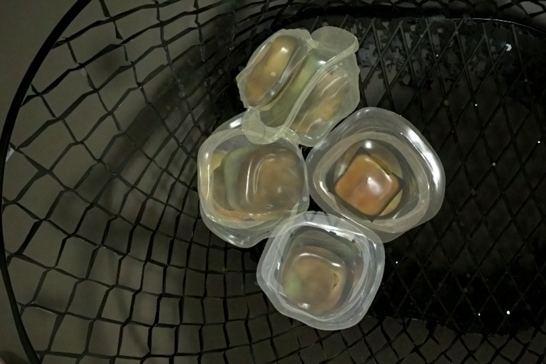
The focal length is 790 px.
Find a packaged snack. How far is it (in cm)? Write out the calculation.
Pixel: (282, 72)
Opposite edges: (235, 92), (358, 86)
Apparent size = √((358 − 235)² + (92 − 86)²) = 123 px
True size ≈ 4.0 cm
Distance = focal length × true size / apparent size = 790 × 4.0 / 123 = 25.7 cm
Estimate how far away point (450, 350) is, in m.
0.30
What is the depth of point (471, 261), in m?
0.29
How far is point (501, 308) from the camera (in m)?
0.29
